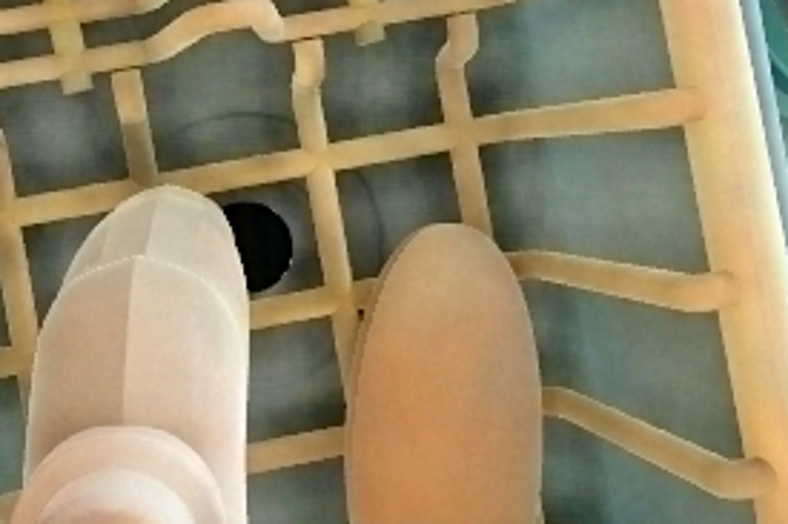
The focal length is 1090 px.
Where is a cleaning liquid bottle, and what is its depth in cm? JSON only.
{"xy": [159, 465], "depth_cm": 9.5}
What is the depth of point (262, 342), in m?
0.19
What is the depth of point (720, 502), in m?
0.16
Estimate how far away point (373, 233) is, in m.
0.20
